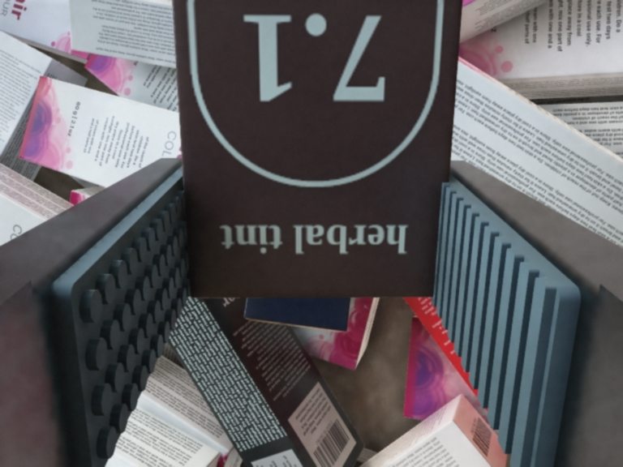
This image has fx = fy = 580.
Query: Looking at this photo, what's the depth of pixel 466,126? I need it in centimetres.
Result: Roughly 19.2 cm
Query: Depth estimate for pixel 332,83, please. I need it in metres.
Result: Roughly 0.090 m
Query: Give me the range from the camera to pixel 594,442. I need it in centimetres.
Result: Roughly 5.0 cm
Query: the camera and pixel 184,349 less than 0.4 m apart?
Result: Yes
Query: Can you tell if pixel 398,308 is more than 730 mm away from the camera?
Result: No
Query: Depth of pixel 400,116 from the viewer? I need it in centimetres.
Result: Roughly 9.2 cm
